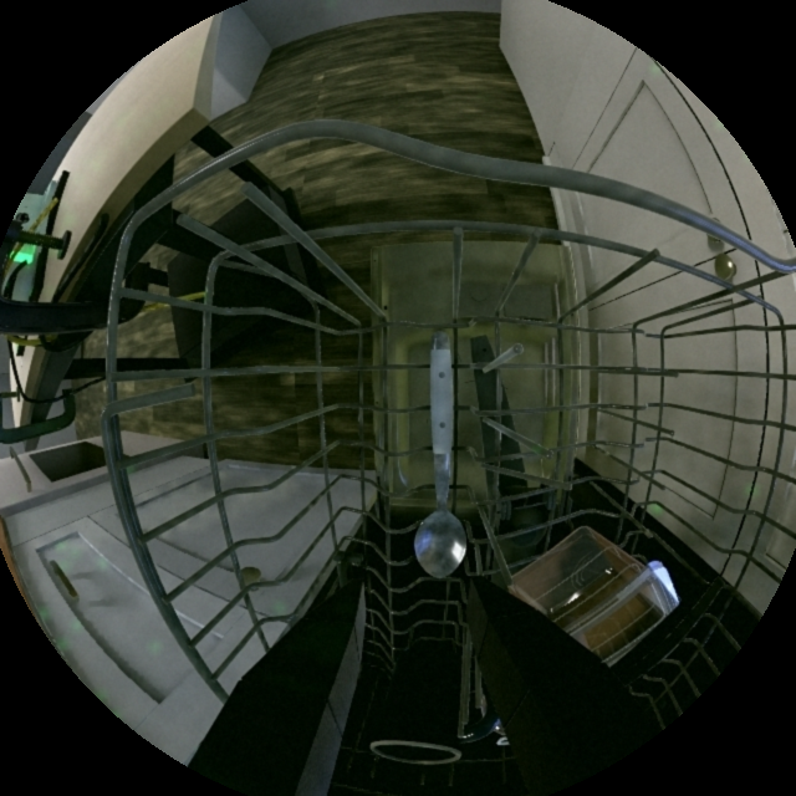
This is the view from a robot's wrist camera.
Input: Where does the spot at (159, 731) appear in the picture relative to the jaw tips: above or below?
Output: Below.
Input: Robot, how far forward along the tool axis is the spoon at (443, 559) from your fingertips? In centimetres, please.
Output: 13.5 centimetres.
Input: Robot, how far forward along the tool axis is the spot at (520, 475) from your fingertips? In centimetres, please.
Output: 7.2 centimetres.
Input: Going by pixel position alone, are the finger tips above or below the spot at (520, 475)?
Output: Below.
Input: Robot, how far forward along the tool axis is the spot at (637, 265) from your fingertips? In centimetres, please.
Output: 2.2 centimetres.
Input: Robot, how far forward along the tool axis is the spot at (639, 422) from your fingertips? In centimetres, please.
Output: 6.8 centimetres.
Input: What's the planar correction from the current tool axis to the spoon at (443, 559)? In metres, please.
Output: Right 0.031 metres and down 0.078 metres.
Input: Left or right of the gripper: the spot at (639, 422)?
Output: Right.
